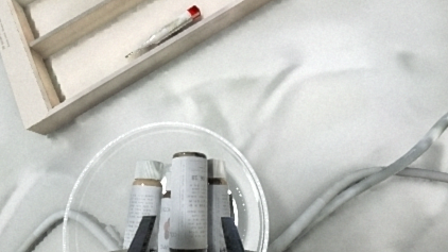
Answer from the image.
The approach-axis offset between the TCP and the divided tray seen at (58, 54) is 18 centimeters.
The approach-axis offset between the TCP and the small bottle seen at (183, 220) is 2 centimeters.
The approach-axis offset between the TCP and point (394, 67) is 11 centimeters.
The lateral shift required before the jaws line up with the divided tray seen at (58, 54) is 15 centimeters to the left.
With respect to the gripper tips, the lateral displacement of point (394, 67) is 18 centimeters to the right.
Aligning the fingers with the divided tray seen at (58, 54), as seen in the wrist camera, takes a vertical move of 11 centimeters up.
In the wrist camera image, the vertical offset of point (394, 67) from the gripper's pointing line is 9 centimeters up.
